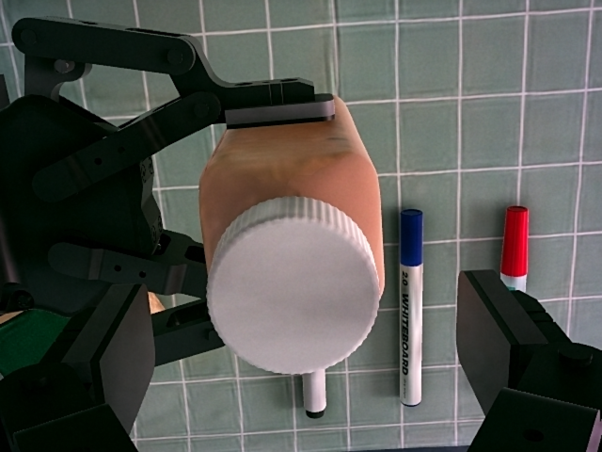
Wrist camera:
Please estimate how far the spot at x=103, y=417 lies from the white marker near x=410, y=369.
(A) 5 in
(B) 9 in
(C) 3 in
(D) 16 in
D
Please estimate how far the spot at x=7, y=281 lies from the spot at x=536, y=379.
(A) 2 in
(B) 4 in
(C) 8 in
C
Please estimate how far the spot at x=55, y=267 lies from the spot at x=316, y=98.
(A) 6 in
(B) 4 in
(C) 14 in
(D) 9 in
B
